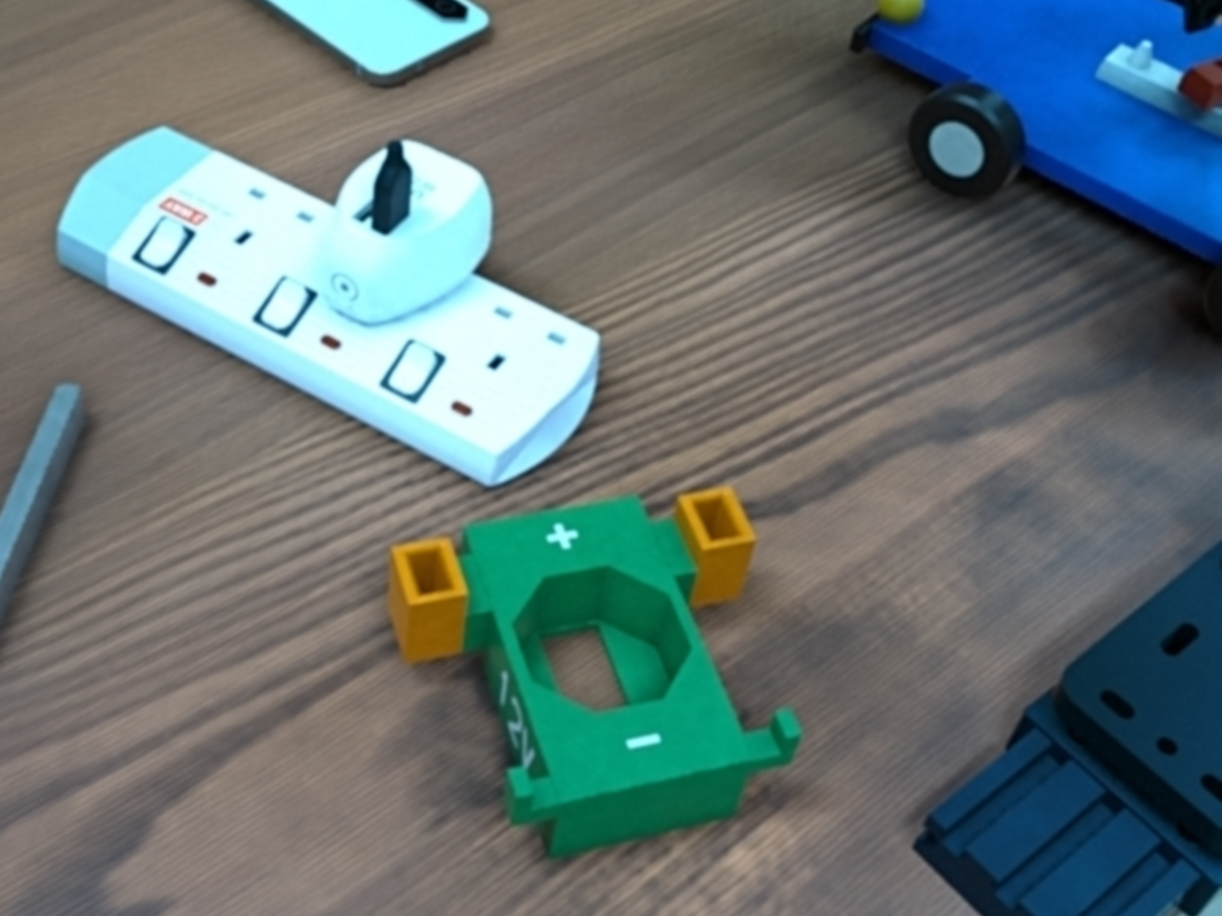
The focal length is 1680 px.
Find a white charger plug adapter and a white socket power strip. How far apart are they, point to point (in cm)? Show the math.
White charger plug adapter: pixel (429, 236), depth ≈ 57.8 cm
White socket power strip: pixel (482, 420), depth ≈ 57.1 cm
Difference across the image ≈ 6.5 cm
Depth difference = 57.8 - 57.1 = 0.7 cm
Distance = √(difference across the image² + depth difference²) = √(6.5² + 0.7²) = 6.5 cm
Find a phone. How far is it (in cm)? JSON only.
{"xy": [391, 24], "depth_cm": 74.7}
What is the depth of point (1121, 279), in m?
0.685
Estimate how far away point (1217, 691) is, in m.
0.494
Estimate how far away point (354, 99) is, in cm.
72.2
